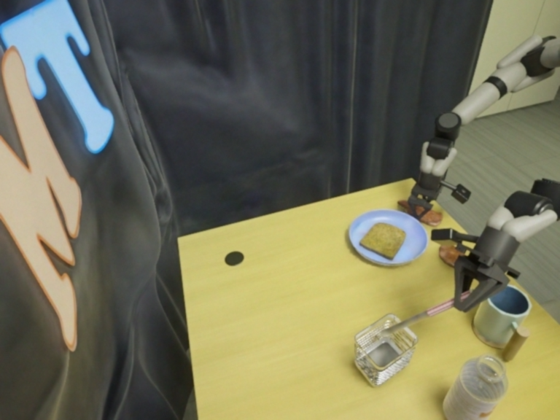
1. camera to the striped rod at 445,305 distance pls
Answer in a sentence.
From the lens, the striped rod at 445,305 is about 63.4 cm away.
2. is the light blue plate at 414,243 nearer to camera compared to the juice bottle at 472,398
No.
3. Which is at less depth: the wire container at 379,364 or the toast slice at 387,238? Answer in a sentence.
Looking at the wire container at 379,364 and the toast slice at 387,238, what sits nearer the lens is the wire container.
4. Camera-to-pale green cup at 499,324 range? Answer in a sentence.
The distance between the lens and the pale green cup at 499,324 is 74.6 cm.
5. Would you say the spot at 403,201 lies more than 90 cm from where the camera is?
Yes.
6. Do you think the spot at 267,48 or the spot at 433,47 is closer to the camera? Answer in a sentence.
Of the spot at 267,48 and the spot at 433,47, the lower depth value goes to the spot at 267,48.
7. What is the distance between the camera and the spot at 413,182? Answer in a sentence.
From the look of it, the spot at 413,182 is 123.4 cm from the camera.
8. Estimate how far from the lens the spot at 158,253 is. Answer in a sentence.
The spot at 158,253 appears at a camera distance of 103.9 cm.
